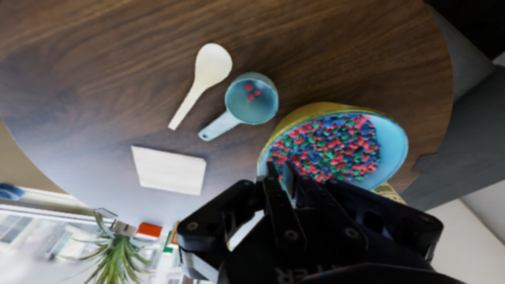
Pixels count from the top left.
From the camera, how far is the white spoon at (213, 72) (cm)? Just the number.
Answer: 19
Along the approach direction, how far must the gripper still advance to reach the bowl at (398, 147) (cm)? Just the number.
Answer: 2
nearest to the jaws — the white napkin at (185, 177) or the point at (16, 127)?
Answer: white napkin at (185, 177)
What's the spacing between the jaw tips and the blue measuring spoon at (269, 106) (cm)? Just the number.
Answer: 8
